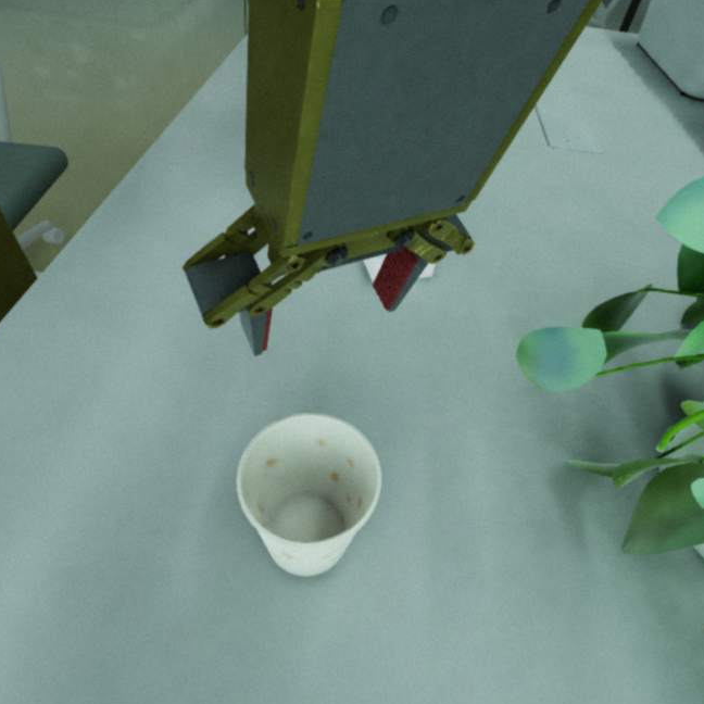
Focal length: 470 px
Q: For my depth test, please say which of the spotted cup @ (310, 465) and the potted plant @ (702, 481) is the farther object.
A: The spotted cup is farther.
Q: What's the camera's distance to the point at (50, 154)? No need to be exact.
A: The point at (50, 154) sits about 1.24 metres away.
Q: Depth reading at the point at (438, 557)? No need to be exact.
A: Somewhere near 0.32 metres.
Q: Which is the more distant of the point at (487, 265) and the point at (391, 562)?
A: That would be the point at (487, 265).
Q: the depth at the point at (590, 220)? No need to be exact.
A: I'd say 0.60 metres.
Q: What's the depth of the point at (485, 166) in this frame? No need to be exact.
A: Its depth is about 0.19 metres.
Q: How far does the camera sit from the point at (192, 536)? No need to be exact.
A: About 0.31 metres.
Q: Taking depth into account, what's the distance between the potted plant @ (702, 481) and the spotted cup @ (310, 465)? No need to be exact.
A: Roughly 0.21 metres in a straight line.
